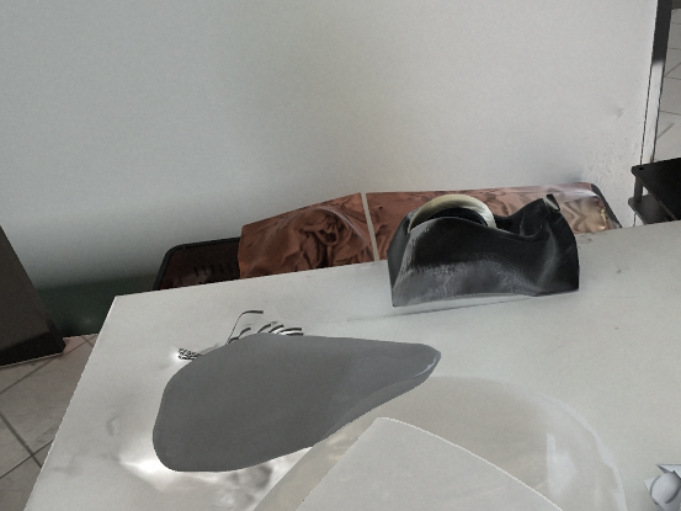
Query: i need the depth for the black tape dispenser at (544, 266)
Round it. Reply in plain English.
Result: Close to 0.70 m.
Query: i need the depth for point (544, 277)
Round it. Reply in plain English.
Result: Close to 0.71 m.
Query: i need the depth for point (227, 276)
Round it. Reply in plain English.
Result: Close to 1.90 m.
